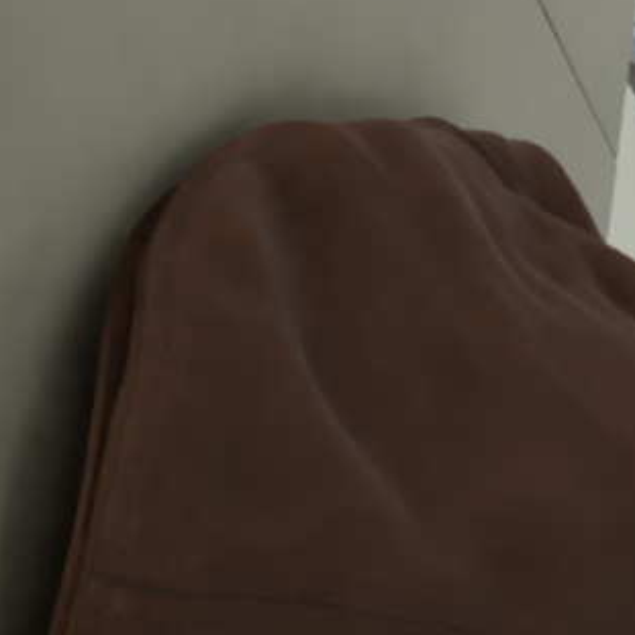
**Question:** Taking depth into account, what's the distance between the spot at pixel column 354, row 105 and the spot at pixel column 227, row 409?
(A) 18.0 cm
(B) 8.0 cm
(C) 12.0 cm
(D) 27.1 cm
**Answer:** C

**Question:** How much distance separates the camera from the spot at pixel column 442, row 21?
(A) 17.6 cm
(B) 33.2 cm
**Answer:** B

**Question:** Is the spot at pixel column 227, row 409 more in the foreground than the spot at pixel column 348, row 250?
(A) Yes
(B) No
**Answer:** A

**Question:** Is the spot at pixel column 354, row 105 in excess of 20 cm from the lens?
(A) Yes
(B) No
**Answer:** A

